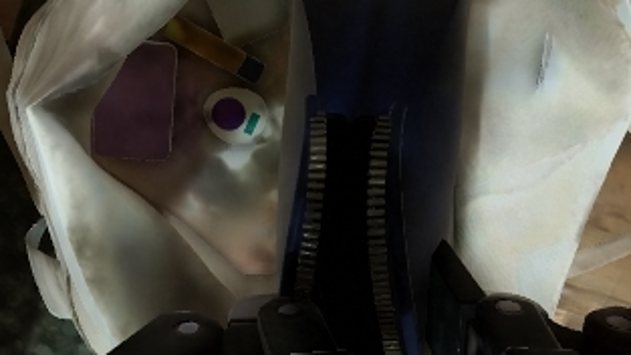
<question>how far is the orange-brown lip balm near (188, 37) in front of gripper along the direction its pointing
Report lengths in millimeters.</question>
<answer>Approx. 267 millimeters.</answer>
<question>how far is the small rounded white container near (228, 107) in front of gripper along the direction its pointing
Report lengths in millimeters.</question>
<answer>Approx. 267 millimeters.</answer>
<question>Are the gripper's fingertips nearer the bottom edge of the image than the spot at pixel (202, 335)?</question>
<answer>No.</answer>
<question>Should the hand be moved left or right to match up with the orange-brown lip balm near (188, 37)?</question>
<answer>Left.</answer>
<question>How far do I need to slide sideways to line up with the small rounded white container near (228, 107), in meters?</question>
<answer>0.047 meters to the left.</answer>
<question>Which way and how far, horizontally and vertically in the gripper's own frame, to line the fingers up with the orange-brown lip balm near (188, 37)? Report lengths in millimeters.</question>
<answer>71 millimeters to the left; 46 millimeters up.</answer>
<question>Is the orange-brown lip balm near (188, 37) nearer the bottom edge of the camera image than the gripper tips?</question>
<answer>No.</answer>
